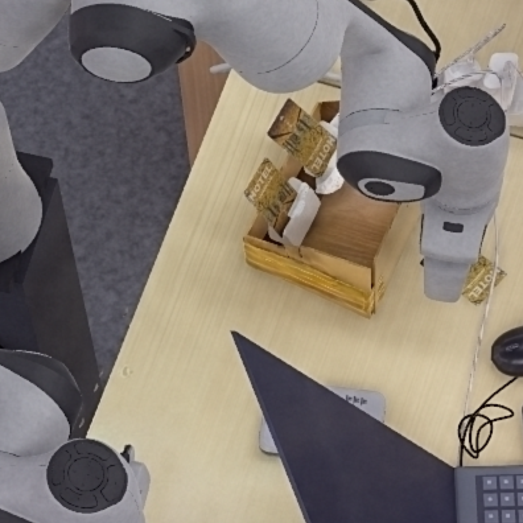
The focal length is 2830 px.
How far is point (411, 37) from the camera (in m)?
2.982
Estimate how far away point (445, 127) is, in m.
2.896
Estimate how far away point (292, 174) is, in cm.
324.9
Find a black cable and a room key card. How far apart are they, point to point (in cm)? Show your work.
Black cable: pixel (424, 25), depth ≈ 323.4 cm
Room key card: pixel (316, 156), depth ≈ 322.7 cm
Gap in the image plane ≈ 19.4 cm
Depth gap = 323.4 − 322.7 = 0.7 cm
Straight-line distance = √(gap in the image plane² + depth gap²) = √(19.4² + 0.7²) = 19.4 cm
